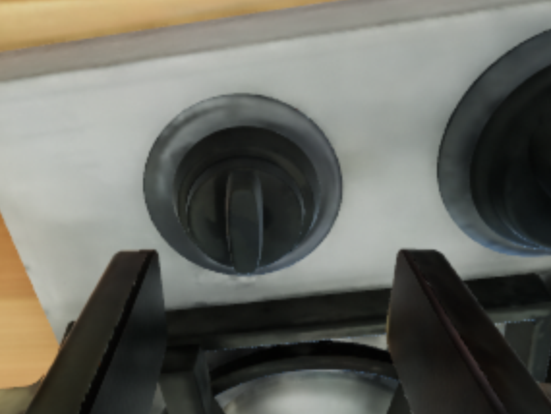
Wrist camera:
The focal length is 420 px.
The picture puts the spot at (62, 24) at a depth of 10.2 cm.
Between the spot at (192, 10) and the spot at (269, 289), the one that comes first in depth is the spot at (192, 10).
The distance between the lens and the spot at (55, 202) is 10.8 cm.
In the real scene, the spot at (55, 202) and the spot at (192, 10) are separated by 6.1 cm, point to point.
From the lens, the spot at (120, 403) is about 5.4 cm away.
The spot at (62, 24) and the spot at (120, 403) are 9.3 cm apart.
